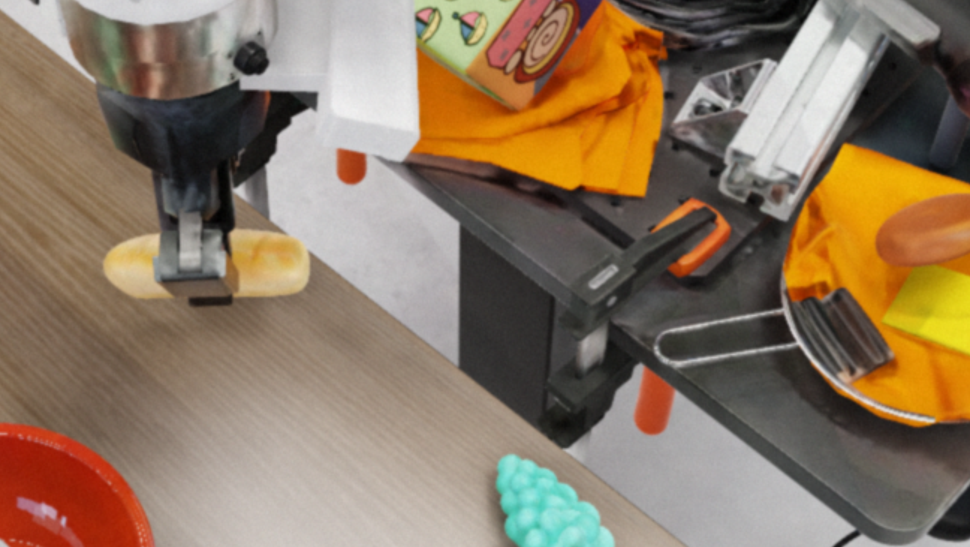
Q1. Let's figure out how wide the black ridged slab at [834, 333] is. Reply in plain English.
A1. That'd be about 0.033 m.

Q2. How much does the black ridged slab at [834, 333] measure along its longest side? Reply in plain English.
A2. It's 0.047 m long.

Q3. Depth estimate for the black ridged slab at [834, 333], please. Reply in plain English.
A3. 0.879 m, roughly.

